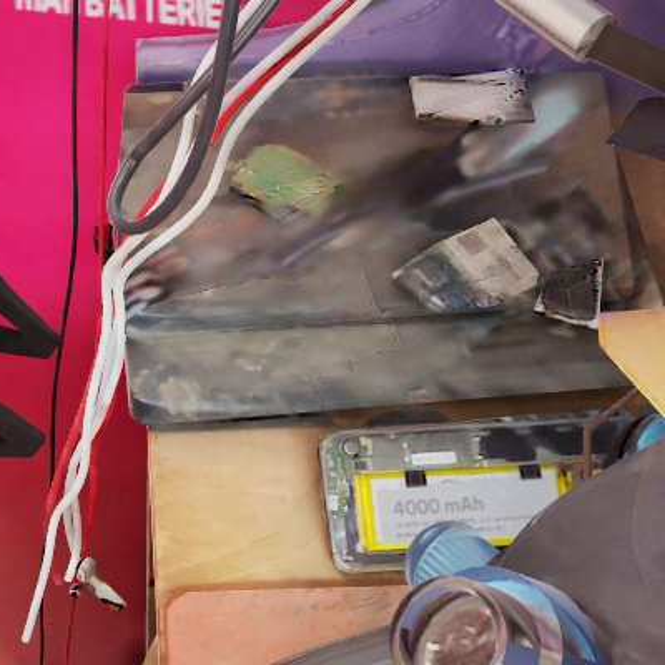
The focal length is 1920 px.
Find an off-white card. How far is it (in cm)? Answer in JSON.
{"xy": [474, 92], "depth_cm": 100.0}
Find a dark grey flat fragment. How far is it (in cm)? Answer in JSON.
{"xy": [582, 301], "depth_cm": 90.7}
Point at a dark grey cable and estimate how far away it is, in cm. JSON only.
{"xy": [228, 52], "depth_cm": 64.7}
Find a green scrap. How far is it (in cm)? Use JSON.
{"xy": [283, 195], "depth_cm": 95.1}
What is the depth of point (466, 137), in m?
0.98
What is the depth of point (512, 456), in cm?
88.8
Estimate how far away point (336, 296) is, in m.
0.91
